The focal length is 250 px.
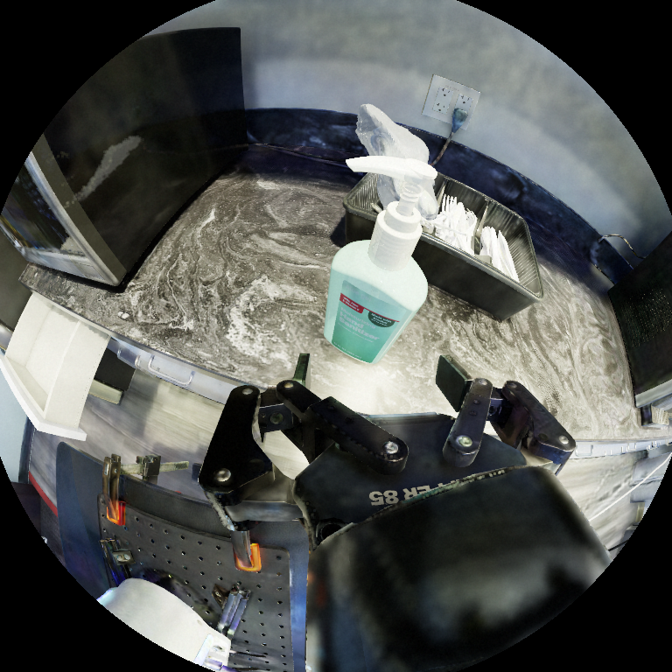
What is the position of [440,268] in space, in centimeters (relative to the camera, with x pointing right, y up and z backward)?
(13.7, 8.9, -29.3)

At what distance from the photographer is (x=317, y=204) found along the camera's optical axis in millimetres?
385

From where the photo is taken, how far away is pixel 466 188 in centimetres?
35.2

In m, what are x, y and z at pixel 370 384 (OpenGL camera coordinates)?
(0.037, -0.053, -0.261)

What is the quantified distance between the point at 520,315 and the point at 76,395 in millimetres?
908

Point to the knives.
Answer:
(504, 247)

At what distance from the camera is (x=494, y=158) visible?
0.41m

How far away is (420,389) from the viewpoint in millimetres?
263

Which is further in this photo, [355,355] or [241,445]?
[355,355]

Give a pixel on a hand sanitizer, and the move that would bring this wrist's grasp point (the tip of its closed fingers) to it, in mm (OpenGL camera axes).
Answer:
(375,295), offset (0, 43, 12)

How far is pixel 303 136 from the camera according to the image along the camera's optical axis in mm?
476

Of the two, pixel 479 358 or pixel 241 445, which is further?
pixel 479 358

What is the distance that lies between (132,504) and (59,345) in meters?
0.56

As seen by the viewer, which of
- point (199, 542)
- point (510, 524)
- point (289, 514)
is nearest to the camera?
point (510, 524)

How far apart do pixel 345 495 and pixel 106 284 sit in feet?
1.55

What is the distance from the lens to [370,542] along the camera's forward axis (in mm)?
32

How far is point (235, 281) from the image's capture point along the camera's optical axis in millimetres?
302

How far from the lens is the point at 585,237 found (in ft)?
1.42

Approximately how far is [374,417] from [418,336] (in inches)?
8.61
